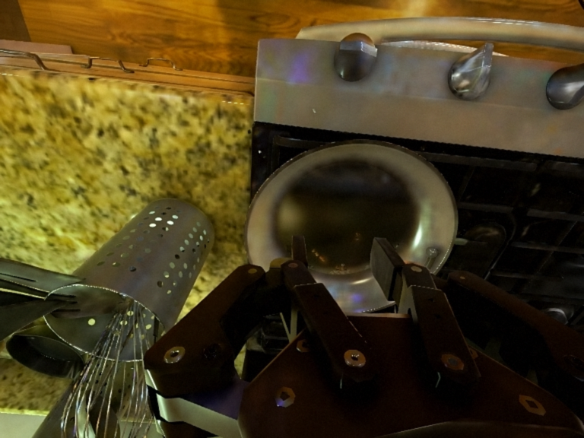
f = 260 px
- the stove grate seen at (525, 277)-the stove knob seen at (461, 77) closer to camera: the stove knob
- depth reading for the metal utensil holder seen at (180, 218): 35 cm
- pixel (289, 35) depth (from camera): 103 cm
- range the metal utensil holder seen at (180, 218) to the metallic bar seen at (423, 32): 41 cm
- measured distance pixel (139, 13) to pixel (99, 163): 102 cm
